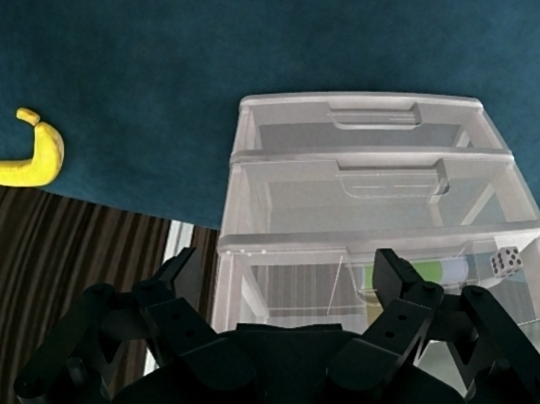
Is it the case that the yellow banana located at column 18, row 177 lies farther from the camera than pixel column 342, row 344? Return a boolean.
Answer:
true
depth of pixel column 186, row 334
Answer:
7.0 centimetres
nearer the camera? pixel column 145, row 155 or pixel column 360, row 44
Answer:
pixel column 360, row 44
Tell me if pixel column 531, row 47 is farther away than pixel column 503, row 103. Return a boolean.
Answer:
false
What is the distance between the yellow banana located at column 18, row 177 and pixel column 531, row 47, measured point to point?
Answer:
52.8 centimetres
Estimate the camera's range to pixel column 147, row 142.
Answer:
27.7 centimetres
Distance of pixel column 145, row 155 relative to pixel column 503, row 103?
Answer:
34.9 centimetres
